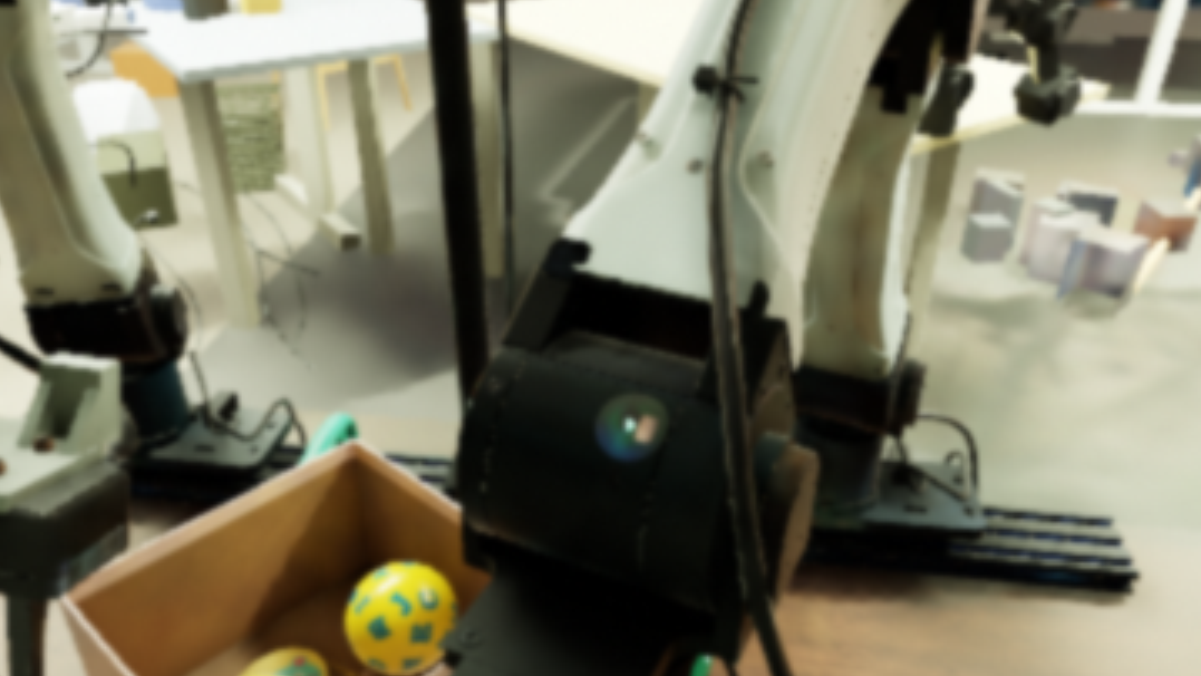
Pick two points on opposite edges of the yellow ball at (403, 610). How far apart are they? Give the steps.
Real span ≈ 6.3 cm
Edge pixels: (379, 672), (421, 566)
Span in pixels = √((421 − 379)² + (672 − 566)²) = 114 px
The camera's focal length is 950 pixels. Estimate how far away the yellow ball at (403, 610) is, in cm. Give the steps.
Depth = focal length × real span ÷ span in pixels = 950 × 6.3 ÷ 114 = 52.5 cm
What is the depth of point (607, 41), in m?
2.067
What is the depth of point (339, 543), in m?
0.624
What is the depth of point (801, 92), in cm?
25.5
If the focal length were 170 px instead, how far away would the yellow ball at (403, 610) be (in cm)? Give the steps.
Depth = focal length × real span ÷ span in pixels = 170 × 6.3 ÷ 114 = 9.4 cm
